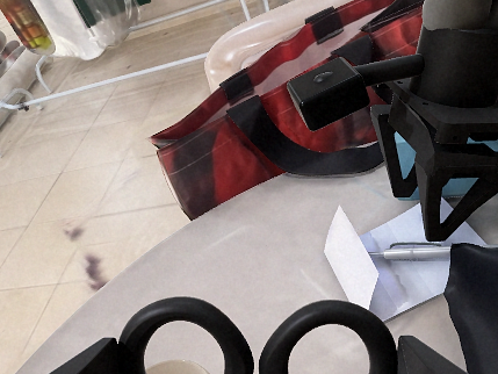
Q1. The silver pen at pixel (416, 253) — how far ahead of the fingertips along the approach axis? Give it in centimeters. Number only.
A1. 25.8

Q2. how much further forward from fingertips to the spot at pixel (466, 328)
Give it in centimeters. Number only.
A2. 16.7

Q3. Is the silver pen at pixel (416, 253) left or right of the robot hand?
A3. right

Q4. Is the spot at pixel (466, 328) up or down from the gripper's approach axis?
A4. down

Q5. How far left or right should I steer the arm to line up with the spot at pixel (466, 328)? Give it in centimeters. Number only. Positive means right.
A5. 13.1

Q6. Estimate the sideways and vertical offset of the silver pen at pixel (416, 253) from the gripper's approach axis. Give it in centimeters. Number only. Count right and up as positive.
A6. (12.5, -12.1)

